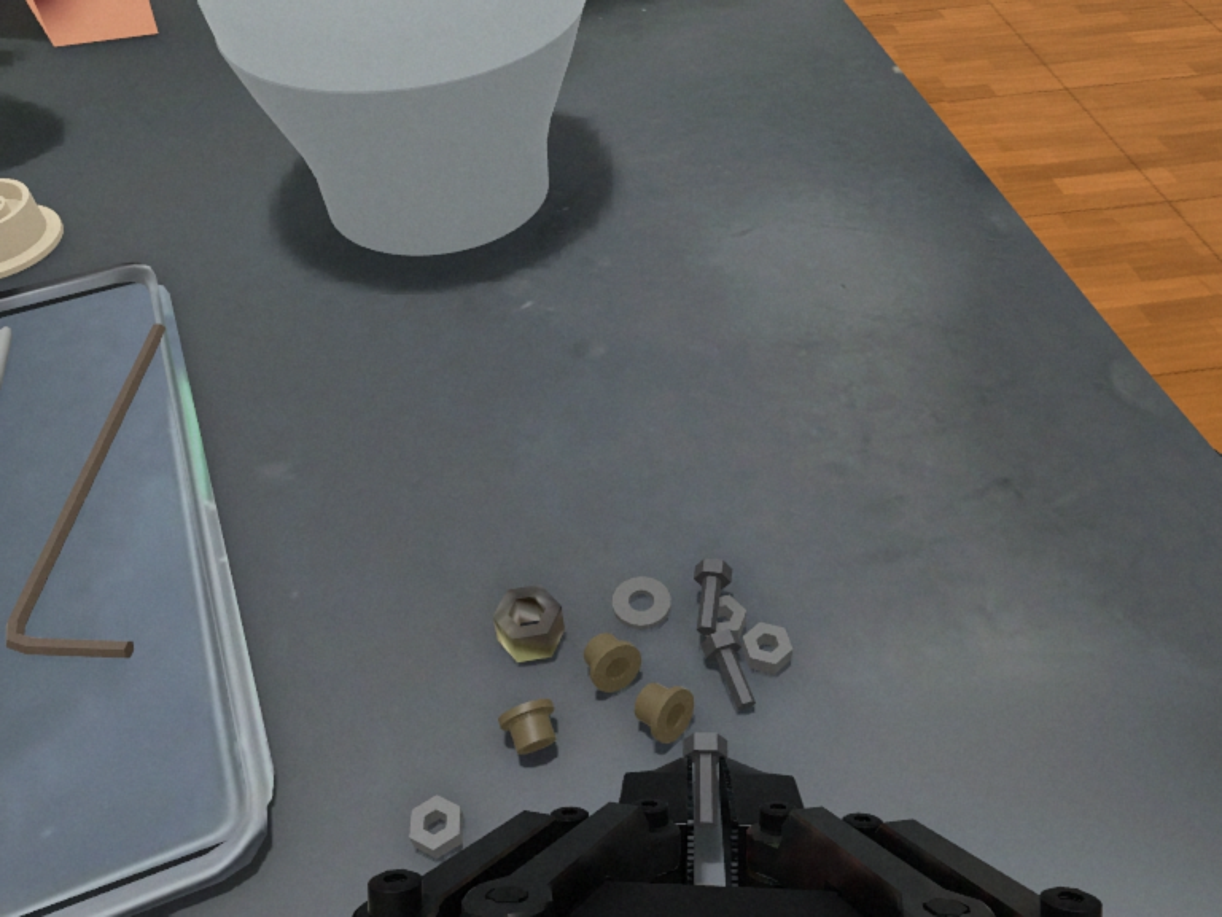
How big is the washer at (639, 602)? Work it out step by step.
True span ≈ 1.6 cm
Edge pixels: (612, 602), (671, 602)
Apparent span = 671 − 612 = 59 px
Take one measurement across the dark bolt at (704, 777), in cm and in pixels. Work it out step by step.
True span ≈ 2.0 cm
Edge pixels: (704, 732), (704, 827)
Apparent span = 827 − 732 = 95 px
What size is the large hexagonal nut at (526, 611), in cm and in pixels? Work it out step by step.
True span ≈ 1.9 cm
Edge pixels: (523, 587), (534, 658)
Apparent span = √((534 − 523)² + (658 − 587)²) = 72 px
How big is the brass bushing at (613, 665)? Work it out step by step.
True span ≈ 1.4 cm
Edge pixels: (590, 641), (629, 681)
Apparent span = √((629 − 590)² + (681 − 641)²) = 56 px
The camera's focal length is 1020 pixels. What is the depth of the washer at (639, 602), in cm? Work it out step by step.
Depth = focal length × true span / apparent span = 1020 × 1.6 / 59 = 27.7 cm
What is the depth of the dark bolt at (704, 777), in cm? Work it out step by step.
Depth = focal length × true span / apparent span = 1020 × 2.0 / 95 = 21.5 cm
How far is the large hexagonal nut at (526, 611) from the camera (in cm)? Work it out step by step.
Depth = focal length × true span / apparent span = 1020 × 1.9 / 72 = 26.9 cm
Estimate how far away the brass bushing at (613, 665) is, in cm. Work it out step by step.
Depth = focal length × true span / apparent span = 1020 × 1.4 / 56 = 25.5 cm
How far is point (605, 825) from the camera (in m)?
0.146
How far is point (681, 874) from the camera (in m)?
0.170
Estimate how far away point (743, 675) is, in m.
0.256
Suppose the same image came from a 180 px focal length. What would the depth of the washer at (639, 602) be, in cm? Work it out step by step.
Depth = focal length × true span / apparent span = 180 × 1.6 / 59 = 4.9 cm
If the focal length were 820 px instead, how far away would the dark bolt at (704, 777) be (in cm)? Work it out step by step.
Depth = focal length × true span / apparent span = 820 × 2.0 / 95 = 17.3 cm
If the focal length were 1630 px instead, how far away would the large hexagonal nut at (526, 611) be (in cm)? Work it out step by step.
Depth = focal length × true span / apparent span = 1630 × 1.9 / 72 = 43.0 cm
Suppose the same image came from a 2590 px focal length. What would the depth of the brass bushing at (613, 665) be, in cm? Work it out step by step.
Depth = focal length × true span / apparent span = 2590 × 1.4 / 56 = 64.7 cm
